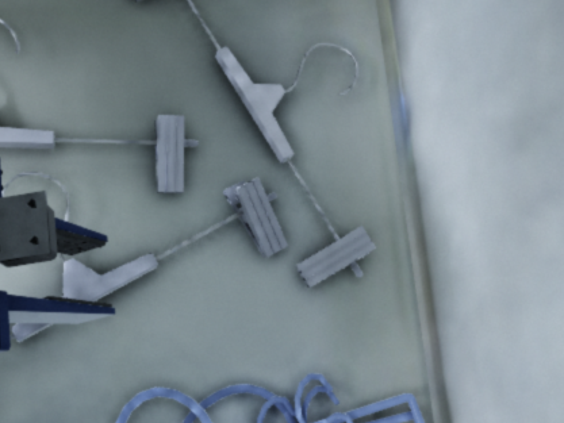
### What distance is the light grey clip assembly located at (254, 214) from the camera at?
A. 154 mm
B. 90 mm
C. 264 mm
D. 452 mm
D. 452 mm

### I'd like the distance from the camera to the spot at (148, 254).
A. 928 mm
B. 90 mm
C. 426 mm
D. 196 mm
C. 426 mm

### Is it the case that the spot at (280, 142) lies farther from the camera than the spot at (61, 231)?
A. No
B. Yes
B. Yes

### How far is the spot at (173, 138) away from the light grey clip assembly located at (254, 214)?
A. 36 mm
B. 76 mm
B. 76 mm

### How far does the spot at (272, 99) lie from the point of view of this shot?
A. 1029 mm
B. 489 mm
B. 489 mm

### i need the depth for the spot at (10, 216)
A. 124 mm
B. 58 mm
C. 266 mm
C. 266 mm

### So how far away from us is the spot at (253, 107) in this picture?
A. 46 mm
B. 484 mm
C. 101 mm
D. 221 mm
B. 484 mm

